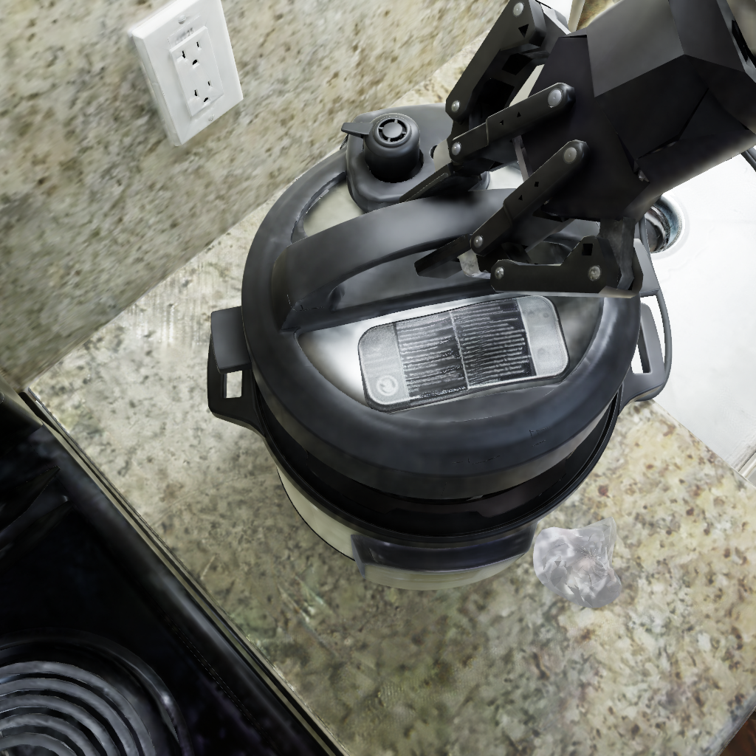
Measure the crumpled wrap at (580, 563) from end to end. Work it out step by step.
Actual size ~ 6.3 cm
Edges: (534, 568), (611, 561)
Apparent size = sqrt((611 - 534)**2 + (568 - 561)**2) = 77 px
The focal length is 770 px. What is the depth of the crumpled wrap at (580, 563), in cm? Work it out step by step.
Distance from the camera = focal length * actual size / apparent size = 770 * 6.3 / 77 = 63.0 cm
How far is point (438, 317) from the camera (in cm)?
40.3
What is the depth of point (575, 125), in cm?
30.6
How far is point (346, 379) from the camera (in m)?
0.392
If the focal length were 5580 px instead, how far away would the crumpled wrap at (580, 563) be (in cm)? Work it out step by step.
Distance from the camera = focal length * actual size / apparent size = 5580 * 6.3 / 77 = 456.5 cm
